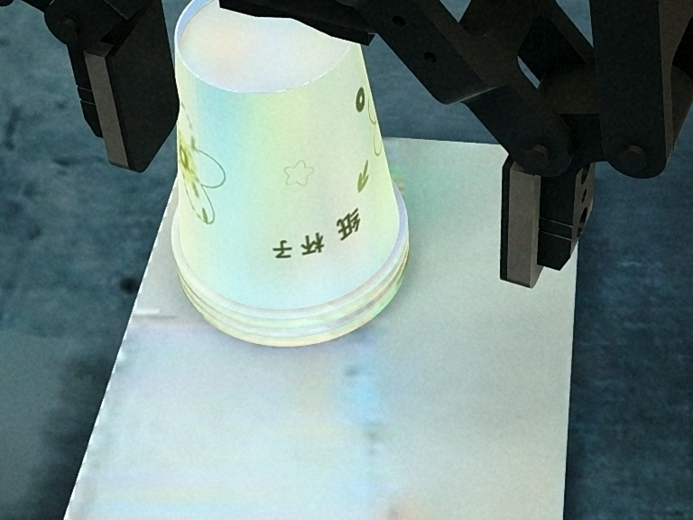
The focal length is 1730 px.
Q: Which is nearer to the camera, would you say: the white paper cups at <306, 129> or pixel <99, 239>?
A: The white paper cups at <306, 129> is closer.
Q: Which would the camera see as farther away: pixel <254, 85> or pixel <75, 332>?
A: Pixel <75, 332>, I'd say.
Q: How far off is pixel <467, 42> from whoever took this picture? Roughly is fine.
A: Somewhere near 31 centimeters.
